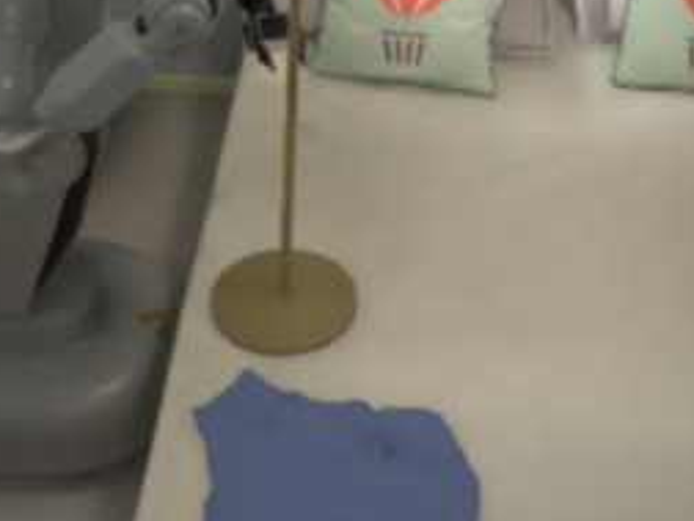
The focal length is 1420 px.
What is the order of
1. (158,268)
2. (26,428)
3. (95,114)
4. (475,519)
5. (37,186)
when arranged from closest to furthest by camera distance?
(95,114) → (475,519) → (37,186) → (26,428) → (158,268)

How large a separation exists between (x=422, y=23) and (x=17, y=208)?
103.0 centimetres

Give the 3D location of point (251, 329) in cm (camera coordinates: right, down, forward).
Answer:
(-17.5, 12.7, 265.8)

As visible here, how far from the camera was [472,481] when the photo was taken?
2406 mm

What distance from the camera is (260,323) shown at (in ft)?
8.75

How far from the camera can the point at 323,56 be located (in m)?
3.29

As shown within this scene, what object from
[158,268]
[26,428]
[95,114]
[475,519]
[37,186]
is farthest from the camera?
[158,268]

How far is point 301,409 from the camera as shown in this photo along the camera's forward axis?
2517 millimetres

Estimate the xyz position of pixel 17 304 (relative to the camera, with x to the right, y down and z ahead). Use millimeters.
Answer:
(-662, 88, 2929)

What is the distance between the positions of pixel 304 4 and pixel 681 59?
0.91 metres

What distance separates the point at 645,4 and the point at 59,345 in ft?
5.00

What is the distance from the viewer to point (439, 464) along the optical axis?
7.943 feet

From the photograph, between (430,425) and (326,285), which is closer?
(430,425)

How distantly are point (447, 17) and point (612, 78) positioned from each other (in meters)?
0.42

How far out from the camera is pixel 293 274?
276.6 cm

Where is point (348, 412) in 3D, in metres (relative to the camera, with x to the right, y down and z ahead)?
(0.003, 0.265, 2.511)

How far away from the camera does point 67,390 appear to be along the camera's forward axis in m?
2.92

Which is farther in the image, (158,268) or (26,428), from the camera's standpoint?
(158,268)

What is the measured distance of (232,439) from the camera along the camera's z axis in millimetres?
2464

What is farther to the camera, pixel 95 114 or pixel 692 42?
pixel 692 42

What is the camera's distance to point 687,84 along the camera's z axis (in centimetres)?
325.6

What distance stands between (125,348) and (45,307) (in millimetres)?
183

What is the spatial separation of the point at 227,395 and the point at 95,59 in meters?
0.74
